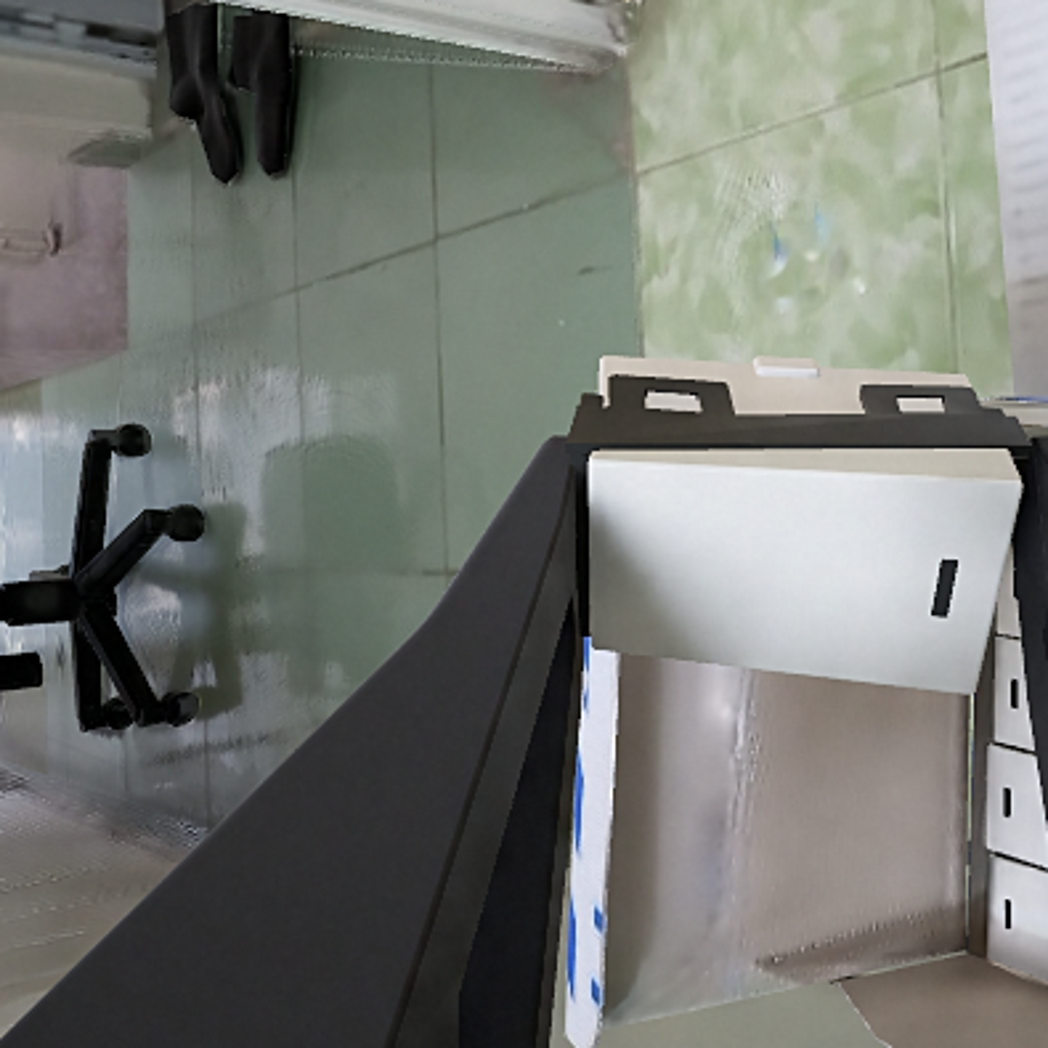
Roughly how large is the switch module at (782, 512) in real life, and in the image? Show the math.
Actual size ≈ 3.8 cm
Endpoints: (575, 488), (1010, 540)
Size in pixels = √((1010 − 575)² + (540 − 488)²) = 438 px
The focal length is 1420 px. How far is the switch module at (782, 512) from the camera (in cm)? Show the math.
Depth = focal length × actual size / size in pixels = 1420 × 3.8 / 438 = 12.3 cm
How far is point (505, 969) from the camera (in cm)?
11.5
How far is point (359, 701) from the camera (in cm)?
9.2
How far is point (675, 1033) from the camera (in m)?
0.91
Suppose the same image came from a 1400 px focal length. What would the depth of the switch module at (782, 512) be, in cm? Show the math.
Depth = focal length × actual size / size in pixels = 1400 × 3.8 / 438 = 12.1 cm
